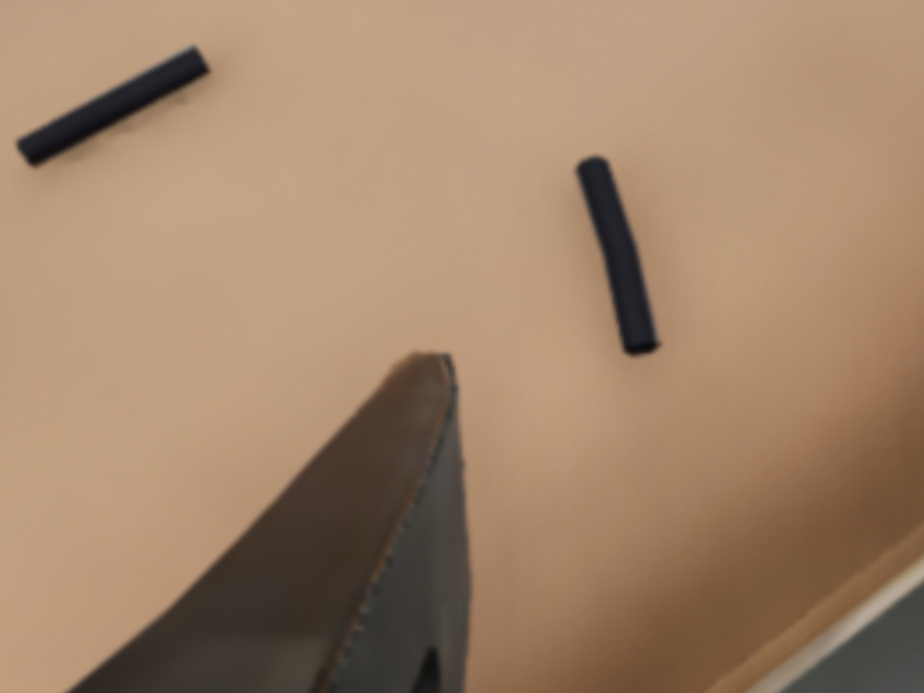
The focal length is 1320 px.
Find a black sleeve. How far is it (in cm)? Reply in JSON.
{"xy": [610, 239], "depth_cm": 11.5}
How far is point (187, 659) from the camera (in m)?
0.052
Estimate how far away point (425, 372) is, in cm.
8.3
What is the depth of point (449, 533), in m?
0.079
